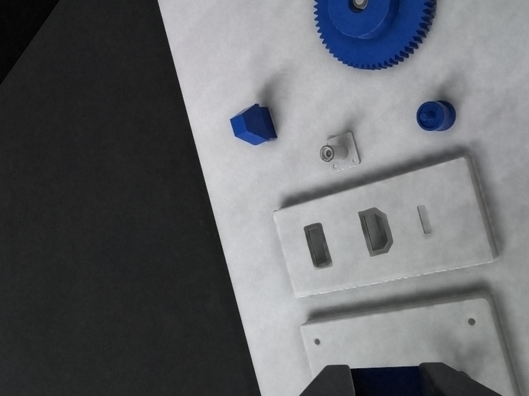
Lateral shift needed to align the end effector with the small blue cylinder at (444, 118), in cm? Around 5.0 centimetres right.
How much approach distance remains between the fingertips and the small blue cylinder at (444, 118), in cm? Still 18.1 centimetres.
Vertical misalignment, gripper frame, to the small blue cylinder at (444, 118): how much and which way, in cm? Estimate: 3.5 centimetres up.
